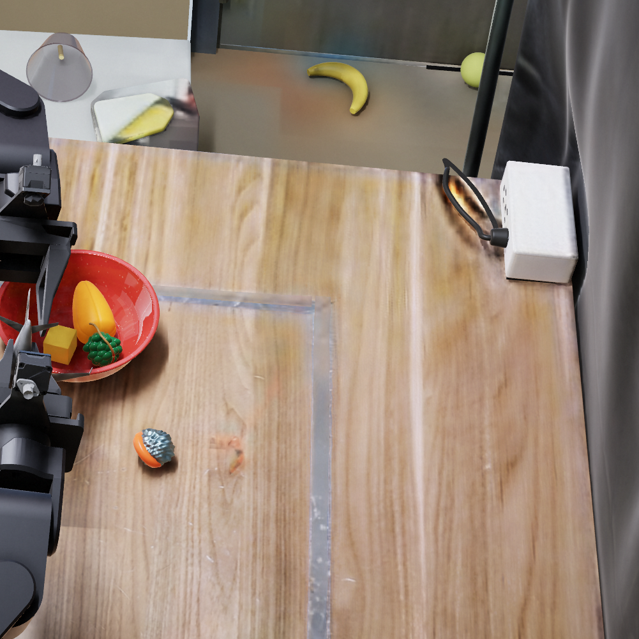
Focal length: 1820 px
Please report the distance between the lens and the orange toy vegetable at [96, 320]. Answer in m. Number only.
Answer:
1.8
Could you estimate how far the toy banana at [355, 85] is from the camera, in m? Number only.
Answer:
3.4
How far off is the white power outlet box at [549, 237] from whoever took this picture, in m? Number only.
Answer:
2.0
